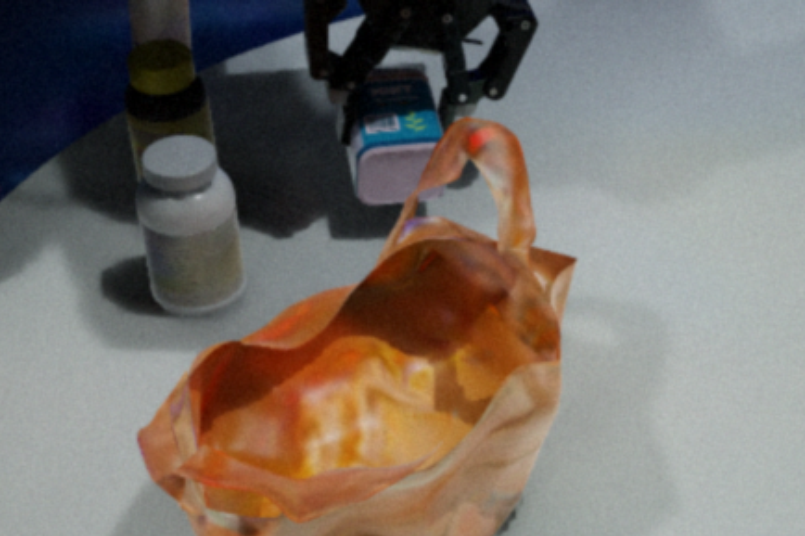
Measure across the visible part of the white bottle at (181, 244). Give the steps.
Actual size ~ 5.4 cm
Endpoints: (145, 249), (239, 237)
Size in pixels = sqrt((239 - 145)**2 + (249 - 237)**2) = 95 px
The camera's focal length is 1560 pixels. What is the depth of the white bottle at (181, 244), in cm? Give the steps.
Distance from the camera = focal length * actual size / size in pixels = 1560 * 5.4 / 95 = 88.7 cm
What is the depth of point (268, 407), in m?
0.834
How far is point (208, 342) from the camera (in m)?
0.901
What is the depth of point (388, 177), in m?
0.943
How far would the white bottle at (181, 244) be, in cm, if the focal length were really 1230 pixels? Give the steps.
Distance from the camera = focal length * actual size / size in pixels = 1230 * 5.4 / 95 = 69.9 cm
